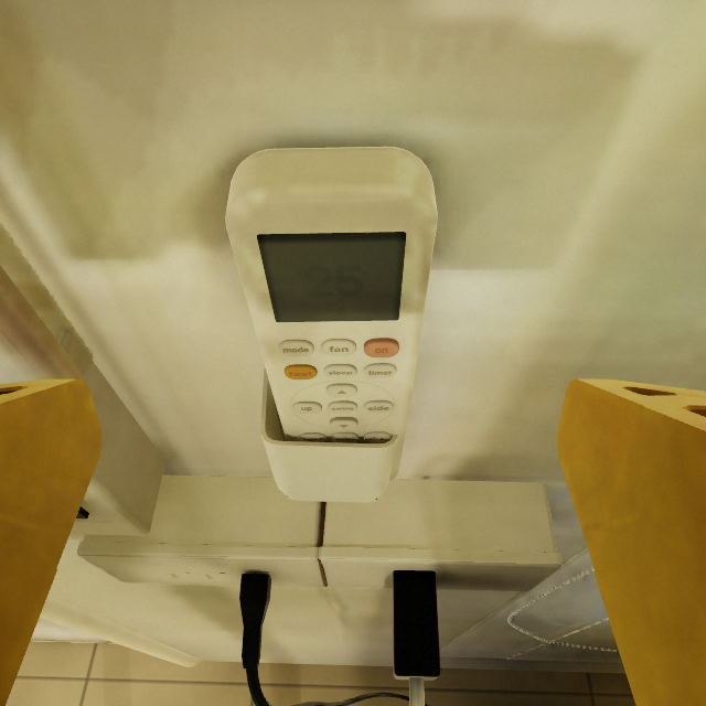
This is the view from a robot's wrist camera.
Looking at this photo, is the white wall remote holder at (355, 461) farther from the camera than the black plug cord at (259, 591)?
No

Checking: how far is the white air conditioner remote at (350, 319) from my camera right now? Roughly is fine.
0.15 m

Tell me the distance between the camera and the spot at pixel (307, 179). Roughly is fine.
0.11 m

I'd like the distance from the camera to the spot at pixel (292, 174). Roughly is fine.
0.12 m

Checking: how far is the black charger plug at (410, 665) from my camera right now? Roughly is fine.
0.27 m

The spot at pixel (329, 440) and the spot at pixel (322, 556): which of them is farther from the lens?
The spot at pixel (322, 556)

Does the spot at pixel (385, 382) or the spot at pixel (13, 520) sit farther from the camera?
The spot at pixel (385, 382)

